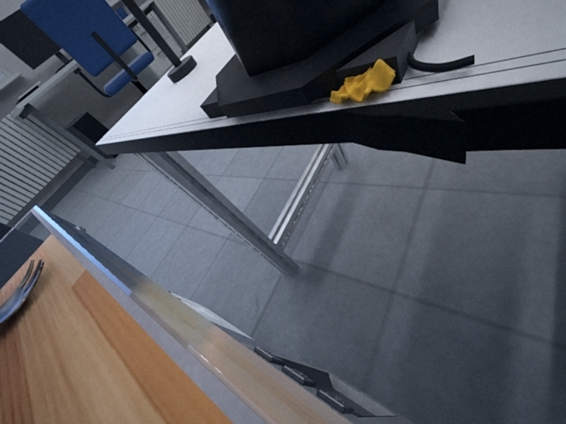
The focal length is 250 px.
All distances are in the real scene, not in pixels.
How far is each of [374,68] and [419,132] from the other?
0.03 meters

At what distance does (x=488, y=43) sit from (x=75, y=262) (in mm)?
221

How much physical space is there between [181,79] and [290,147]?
796 mm

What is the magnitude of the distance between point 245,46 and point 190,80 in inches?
7.92

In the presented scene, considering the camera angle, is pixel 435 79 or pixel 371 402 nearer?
pixel 435 79

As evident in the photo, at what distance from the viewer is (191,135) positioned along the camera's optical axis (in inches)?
7.86

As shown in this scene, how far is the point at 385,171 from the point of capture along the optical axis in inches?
30.39

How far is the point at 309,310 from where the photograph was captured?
637mm

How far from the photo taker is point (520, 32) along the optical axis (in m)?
0.09

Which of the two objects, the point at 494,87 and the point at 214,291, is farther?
the point at 214,291

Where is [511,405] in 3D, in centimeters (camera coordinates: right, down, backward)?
(36.0, 30.5, -39.1)

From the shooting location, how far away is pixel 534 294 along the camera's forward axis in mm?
450

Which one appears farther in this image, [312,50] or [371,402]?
[371,402]

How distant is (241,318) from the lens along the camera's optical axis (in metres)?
0.72

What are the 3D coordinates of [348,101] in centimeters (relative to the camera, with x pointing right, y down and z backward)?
(3.0, -5.0, -11.3)

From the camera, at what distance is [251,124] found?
0.495 ft

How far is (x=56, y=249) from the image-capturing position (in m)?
0.17
